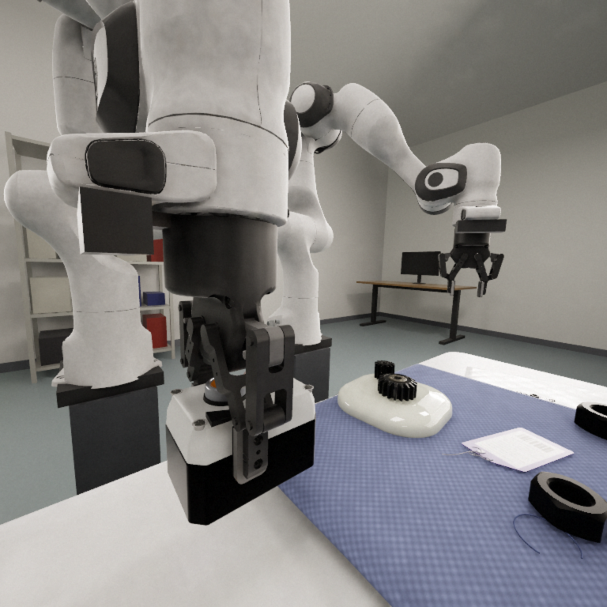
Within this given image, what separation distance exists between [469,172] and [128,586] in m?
0.82

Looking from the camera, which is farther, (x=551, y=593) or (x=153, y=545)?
(x=153, y=545)

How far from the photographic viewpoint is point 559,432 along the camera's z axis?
35.2 centimetres

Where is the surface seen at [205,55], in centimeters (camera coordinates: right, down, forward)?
(-5.0, -12.5, 14.1)

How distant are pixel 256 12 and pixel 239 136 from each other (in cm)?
6.3

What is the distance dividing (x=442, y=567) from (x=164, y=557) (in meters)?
0.21

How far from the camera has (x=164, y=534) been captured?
0.776 ft

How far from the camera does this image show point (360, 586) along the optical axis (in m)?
0.20

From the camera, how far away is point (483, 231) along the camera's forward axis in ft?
1.95

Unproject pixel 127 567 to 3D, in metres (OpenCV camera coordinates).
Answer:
(-0.133, 0.200, 0.210)

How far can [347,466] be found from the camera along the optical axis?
0.28m

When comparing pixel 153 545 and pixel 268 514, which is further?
pixel 268 514

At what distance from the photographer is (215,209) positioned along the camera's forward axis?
150 mm

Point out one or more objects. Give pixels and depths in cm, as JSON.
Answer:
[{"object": "white plate", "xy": [396, 418], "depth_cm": 34.2}]

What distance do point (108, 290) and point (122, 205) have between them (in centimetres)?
48.9

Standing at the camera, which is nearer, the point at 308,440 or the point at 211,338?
the point at 211,338

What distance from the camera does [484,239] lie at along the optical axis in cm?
63.4

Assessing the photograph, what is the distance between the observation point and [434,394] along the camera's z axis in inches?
15.61
